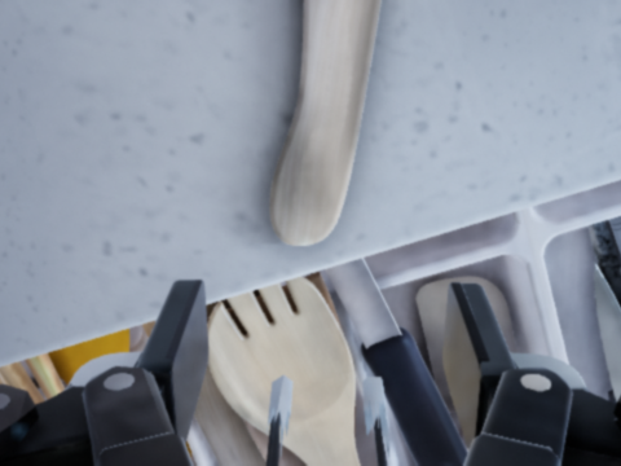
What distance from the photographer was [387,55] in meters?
0.217

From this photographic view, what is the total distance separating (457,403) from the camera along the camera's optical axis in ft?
0.507

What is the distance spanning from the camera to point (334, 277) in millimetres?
348

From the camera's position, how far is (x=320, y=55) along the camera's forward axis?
210mm

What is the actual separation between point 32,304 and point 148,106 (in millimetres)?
74

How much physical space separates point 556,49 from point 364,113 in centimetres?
5.8

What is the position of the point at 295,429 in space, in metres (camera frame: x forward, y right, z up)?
(0.361, -0.007, -0.094)

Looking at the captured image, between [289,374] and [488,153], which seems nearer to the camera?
[488,153]

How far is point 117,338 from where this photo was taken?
0.351 meters

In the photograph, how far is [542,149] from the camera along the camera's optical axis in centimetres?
22.3

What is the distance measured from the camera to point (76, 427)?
12.2 cm

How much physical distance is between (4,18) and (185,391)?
0.132 m

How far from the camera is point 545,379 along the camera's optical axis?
0.123 metres

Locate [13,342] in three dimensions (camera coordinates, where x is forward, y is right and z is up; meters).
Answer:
(0.243, -0.096, -0.035)

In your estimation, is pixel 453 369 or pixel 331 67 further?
pixel 331 67

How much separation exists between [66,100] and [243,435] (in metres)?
0.216

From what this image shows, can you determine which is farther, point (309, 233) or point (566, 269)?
point (566, 269)
